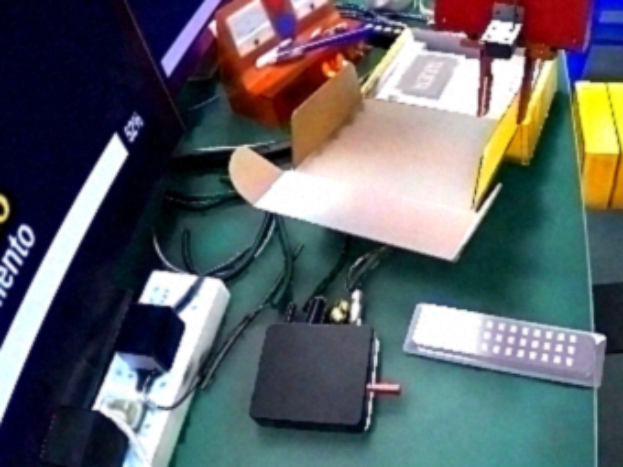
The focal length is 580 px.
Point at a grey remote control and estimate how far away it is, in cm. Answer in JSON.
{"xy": [484, 347], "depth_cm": 52.3}
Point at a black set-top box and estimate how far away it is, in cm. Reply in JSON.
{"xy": [310, 376], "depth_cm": 51.8}
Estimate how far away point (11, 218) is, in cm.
41.8
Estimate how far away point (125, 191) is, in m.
0.585
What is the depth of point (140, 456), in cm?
45.1
